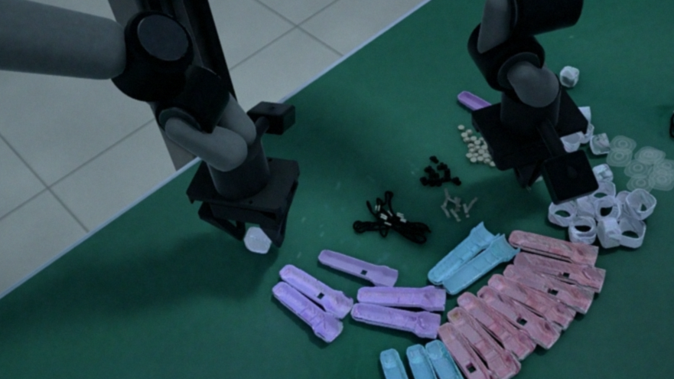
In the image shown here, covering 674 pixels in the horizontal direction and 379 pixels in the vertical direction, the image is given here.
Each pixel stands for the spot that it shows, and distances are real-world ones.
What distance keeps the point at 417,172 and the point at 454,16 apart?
285mm

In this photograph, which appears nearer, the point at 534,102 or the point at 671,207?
the point at 534,102

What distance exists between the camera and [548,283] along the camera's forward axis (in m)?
0.873

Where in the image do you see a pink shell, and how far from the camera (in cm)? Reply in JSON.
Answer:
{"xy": [555, 268], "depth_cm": 88.6}

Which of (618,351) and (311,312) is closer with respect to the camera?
(618,351)

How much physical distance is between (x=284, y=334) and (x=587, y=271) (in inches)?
12.37

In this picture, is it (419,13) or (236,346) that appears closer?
(236,346)

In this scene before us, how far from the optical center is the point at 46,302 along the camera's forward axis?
94.3cm

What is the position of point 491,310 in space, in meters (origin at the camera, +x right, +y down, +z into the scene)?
(0.153, 0.120, 0.855)

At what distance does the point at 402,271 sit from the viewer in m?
0.911

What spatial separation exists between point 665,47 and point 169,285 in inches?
26.49

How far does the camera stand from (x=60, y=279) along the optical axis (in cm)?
96.2

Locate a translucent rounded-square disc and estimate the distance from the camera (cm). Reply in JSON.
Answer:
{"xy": [662, 171], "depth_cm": 94.3}

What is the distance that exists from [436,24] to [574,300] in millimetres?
464

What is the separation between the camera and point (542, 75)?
0.793 metres

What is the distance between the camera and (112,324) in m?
0.913

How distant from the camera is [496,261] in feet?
2.917

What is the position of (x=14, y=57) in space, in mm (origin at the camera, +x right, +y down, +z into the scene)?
(-258, -106, 686)

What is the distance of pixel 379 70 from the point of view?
1123 mm

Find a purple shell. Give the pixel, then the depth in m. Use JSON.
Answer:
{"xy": [405, 320], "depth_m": 0.867}
